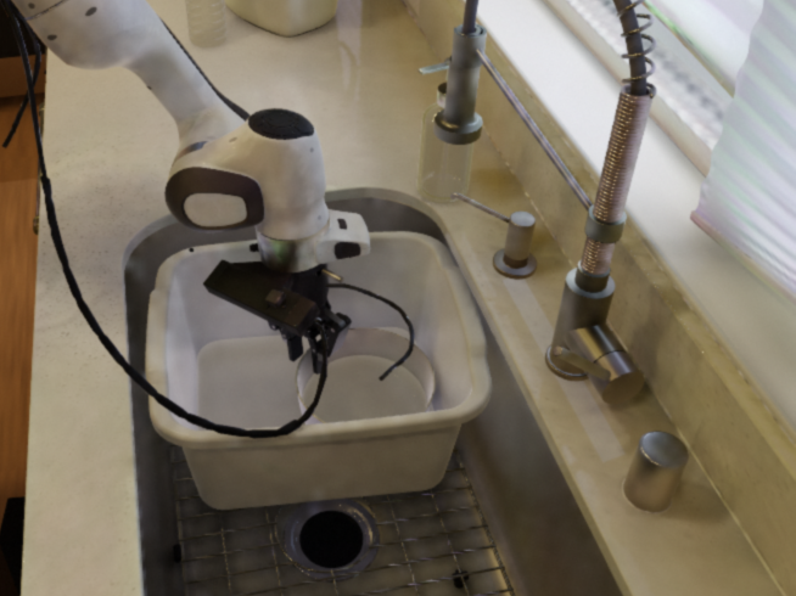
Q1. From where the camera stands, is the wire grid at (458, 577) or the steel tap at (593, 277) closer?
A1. the steel tap

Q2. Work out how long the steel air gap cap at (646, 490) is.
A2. 3.0 inches

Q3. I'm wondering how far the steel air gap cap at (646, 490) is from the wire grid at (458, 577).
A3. 11.3 inches

